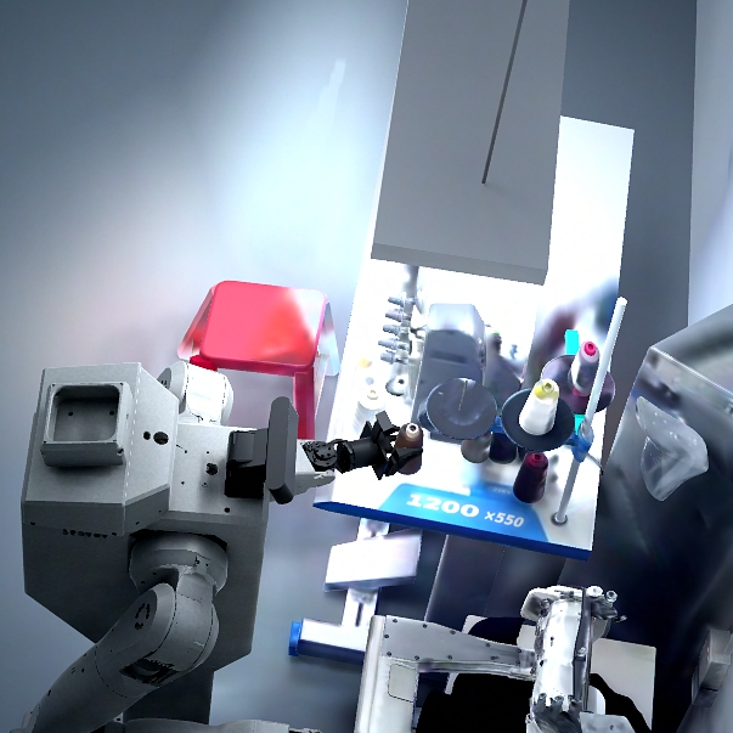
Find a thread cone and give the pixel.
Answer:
(588, 357)

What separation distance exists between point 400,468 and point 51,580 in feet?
3.21

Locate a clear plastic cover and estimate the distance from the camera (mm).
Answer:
(674, 457), 4205 mm

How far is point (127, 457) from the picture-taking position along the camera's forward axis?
10.762 ft

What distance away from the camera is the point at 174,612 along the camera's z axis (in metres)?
3.29

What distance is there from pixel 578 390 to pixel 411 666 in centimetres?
62.8

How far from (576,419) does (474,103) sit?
123.8cm

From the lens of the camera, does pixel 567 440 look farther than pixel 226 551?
Yes

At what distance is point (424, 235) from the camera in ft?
9.56

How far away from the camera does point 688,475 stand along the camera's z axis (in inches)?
164.91

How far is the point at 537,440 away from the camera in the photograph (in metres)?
4.12

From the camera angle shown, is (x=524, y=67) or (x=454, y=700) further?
(x=454, y=700)

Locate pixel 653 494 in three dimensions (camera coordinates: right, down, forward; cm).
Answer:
(56.4, 25.1, 421.7)

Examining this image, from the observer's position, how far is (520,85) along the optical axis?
3103 mm

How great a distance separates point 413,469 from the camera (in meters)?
4.32

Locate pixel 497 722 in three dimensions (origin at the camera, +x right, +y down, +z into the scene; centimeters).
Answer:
(27.1, 73.5, 442.2)

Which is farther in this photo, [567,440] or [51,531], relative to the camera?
[567,440]

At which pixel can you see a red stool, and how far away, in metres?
(266, 316), 5.127 metres

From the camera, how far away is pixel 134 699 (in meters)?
3.42

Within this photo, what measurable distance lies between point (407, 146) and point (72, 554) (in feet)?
2.99
